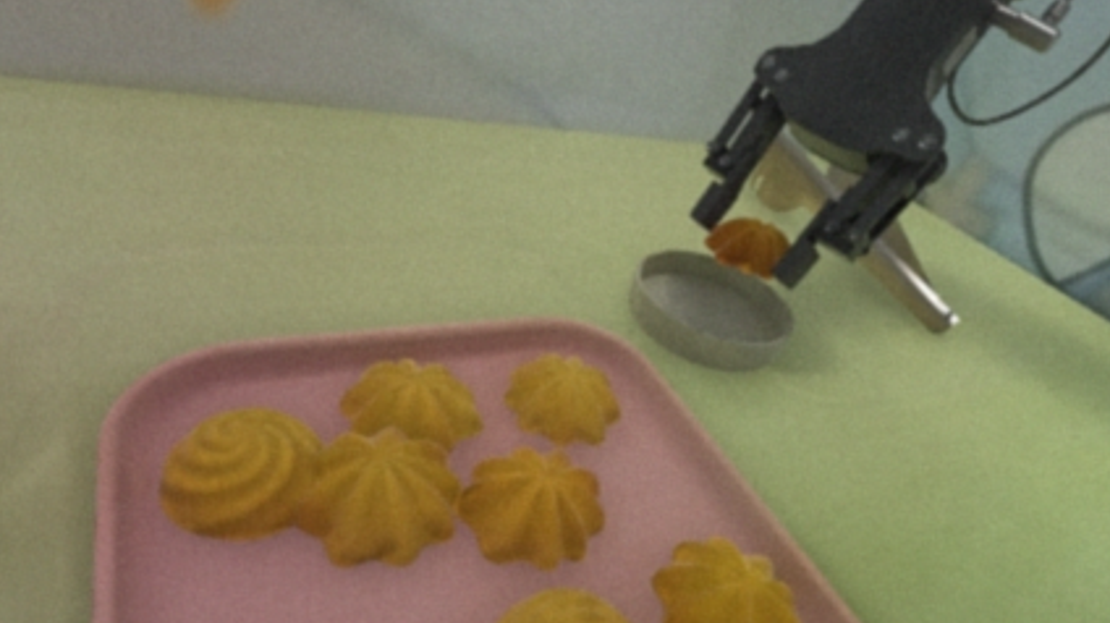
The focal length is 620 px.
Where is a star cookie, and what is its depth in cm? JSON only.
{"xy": [750, 247], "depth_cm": 27.0}
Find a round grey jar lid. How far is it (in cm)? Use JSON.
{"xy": [718, 307], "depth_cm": 31.7}
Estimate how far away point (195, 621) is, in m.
0.139
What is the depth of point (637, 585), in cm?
17.7
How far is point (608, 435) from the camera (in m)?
0.222
